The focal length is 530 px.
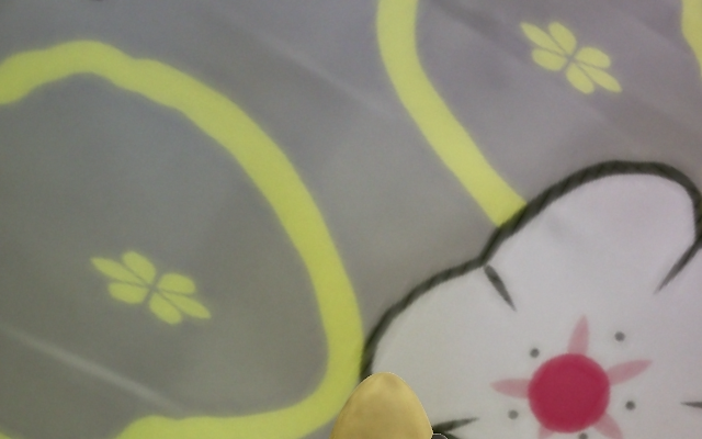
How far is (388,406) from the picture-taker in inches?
3.90

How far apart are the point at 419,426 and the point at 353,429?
0.040ft

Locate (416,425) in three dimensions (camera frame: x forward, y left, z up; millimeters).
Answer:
(98, -12, -38)

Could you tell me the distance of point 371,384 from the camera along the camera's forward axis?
0.340ft

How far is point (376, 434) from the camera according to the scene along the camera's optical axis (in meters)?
0.096

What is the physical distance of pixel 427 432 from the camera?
0.099 metres

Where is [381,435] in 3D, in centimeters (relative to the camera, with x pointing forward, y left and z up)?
(9.5, -0.5, -3.9)

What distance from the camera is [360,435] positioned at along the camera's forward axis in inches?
3.78

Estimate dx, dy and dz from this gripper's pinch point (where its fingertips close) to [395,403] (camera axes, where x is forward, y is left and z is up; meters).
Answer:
(-0.007, -0.003, 0.016)

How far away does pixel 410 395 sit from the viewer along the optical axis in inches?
4.06

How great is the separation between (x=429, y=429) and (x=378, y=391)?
0.012m

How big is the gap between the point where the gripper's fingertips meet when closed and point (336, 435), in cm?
1.5

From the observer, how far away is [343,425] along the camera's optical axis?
0.099 m

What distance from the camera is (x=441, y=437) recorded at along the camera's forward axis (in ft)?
0.328

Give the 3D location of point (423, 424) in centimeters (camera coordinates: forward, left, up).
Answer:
(10.0, -1.4, -3.9)

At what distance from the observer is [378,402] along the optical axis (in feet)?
0.327
